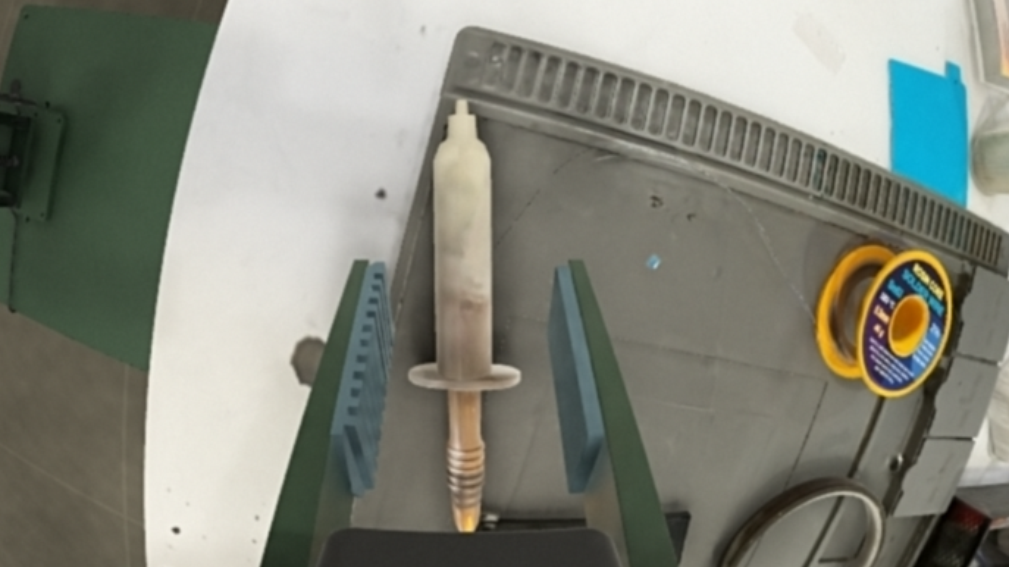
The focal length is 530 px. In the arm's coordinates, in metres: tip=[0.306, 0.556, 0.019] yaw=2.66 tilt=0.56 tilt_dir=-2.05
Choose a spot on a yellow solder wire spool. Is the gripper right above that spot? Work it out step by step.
Yellow solder wire spool: at (873, 300)
Going straight down, the gripper lands at: (468, 282)
Error right in the image ≈ 0.141 m
Error up in the image ≈ -0.009 m
Image right, in the arm's axes = (cos(yaw), sin(yaw)) = (cos(2.66), sin(2.66)) = (-0.886, 0.463)
Image up, in the arm's axes = (-sin(yaw), cos(yaw)) = (-0.463, -0.886)
Move = error right × image right + error up × image up = 0.141 × (-0.886, 0.463) + (-0.009) × (-0.463, -0.886) = (-0.121, 0.073) m
Goal = tip + move = (0.306, 0.556) + (-0.121, 0.073) = (0.185, 0.629) m
Distance to move = √((-0.121)² + 0.073²) = 0.141 m
Lined up (within 0.02 m)? 0.141 ≥ 0.02, so no
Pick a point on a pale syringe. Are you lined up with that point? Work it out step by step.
Pale syringe: at (457, 337)
Going straight down, the gripper lands at: (468, 282)
Error right in the image ≈ -0.003 m
Error up in the image ≈ -0.016 m
Image right, in the arm's axes = (cos(yaw), sin(yaw)) = (cos(2.66), sin(2.66)) = (-0.886, 0.463)
Image up, in the arm's axes = (-sin(yaw), cos(yaw)) = (-0.463, -0.886)
Move = error right × image right + error up × image up = -0.003 × (-0.886, 0.463) + (-0.016) × (-0.463, -0.886) = (0.010, 0.013) m
Goal = tip + move = (0.306, 0.556) + (0.010, 0.013) = (0.316, 0.569) m
Distance to move = √(0.010² + 0.013²) = 0.016 m
Lined up (within 0.02 m)? 0.016 < 0.02, so yes
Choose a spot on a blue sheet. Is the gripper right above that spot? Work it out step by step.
Blue sheet: at (933, 115)
Going straight down, the gripper lands at: (468, 282)
Error right in the image ≈ 0.210 m
Error up in the image ≈ 0.065 m
Image right, in the arm's axes = (cos(yaw), sin(yaw)) = (cos(2.66), sin(2.66)) = (-0.886, 0.463)
Image up, in the arm's axes = (-sin(yaw), cos(yaw)) = (-0.463, -0.886)
Move = error right × image right + error up × image up = 0.210 × (-0.886, 0.463) + 0.065 × (-0.463, -0.886) = (-0.216, 0.040) m
Goal = tip + move = (0.306, 0.556) + (-0.216, 0.040) = (0.090, 0.596) m
Distance to move = √((-0.216)² + 0.040²) = 0.220 m
Lined up (within 0.02 m)? 0.220 ≥ 0.02, so no
